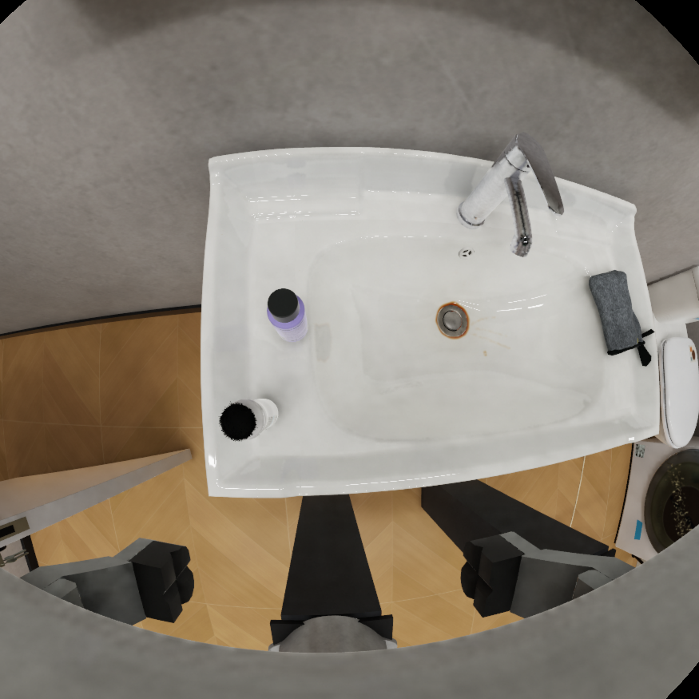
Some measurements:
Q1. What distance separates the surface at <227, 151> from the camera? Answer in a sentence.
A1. The camera's distance to the surface at <227, 151> comes out to 38.1 cm.

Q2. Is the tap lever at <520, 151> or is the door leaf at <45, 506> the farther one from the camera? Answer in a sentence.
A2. Of the tap lever at <520, 151> and the door leaf at <45, 506>, the more remote from the camera is the door leaf.

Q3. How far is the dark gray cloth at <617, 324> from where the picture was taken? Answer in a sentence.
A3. The depth of the dark gray cloth at <617, 324> is 44.6 cm.

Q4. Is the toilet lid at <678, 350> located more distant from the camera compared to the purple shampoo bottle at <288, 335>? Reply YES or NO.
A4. YES

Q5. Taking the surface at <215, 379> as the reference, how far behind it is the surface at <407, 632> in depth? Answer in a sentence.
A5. With the surface at <215, 379> set to zero depth, the surface at <407, 632> sits at 65.6 cm.

